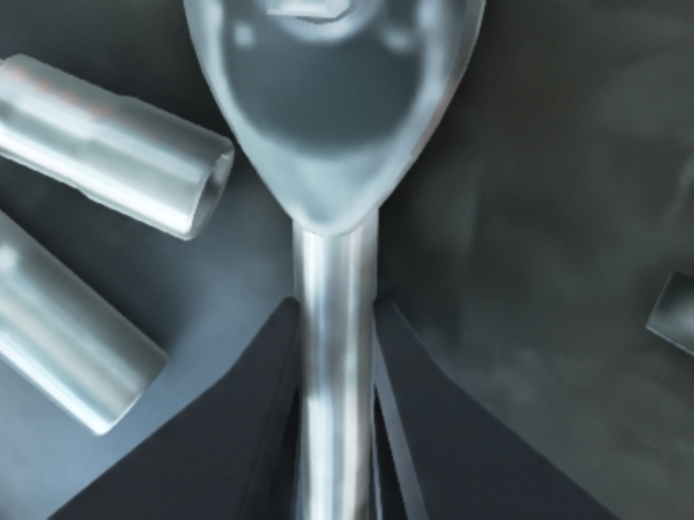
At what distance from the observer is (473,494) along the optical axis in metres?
0.081

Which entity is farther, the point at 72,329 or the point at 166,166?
the point at 72,329

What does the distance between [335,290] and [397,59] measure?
38mm

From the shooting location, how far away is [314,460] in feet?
0.495

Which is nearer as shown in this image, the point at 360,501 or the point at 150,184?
the point at 150,184

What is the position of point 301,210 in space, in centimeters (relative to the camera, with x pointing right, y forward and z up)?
(-0.7, 12.7, 0.7)

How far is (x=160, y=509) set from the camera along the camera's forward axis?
0.078 meters

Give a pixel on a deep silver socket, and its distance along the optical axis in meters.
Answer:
(0, 304), 0.144 meters

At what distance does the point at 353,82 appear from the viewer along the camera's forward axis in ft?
0.381

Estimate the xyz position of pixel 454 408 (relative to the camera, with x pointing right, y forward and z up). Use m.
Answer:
(0.013, 0.099, -0.017)

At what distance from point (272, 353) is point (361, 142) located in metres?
0.032

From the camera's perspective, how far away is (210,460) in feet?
0.286

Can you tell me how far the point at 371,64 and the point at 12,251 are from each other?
7.4cm

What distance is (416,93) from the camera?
11.5 cm

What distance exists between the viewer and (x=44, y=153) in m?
0.130

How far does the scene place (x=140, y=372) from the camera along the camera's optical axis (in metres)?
0.150

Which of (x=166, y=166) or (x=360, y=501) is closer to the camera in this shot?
(x=166, y=166)
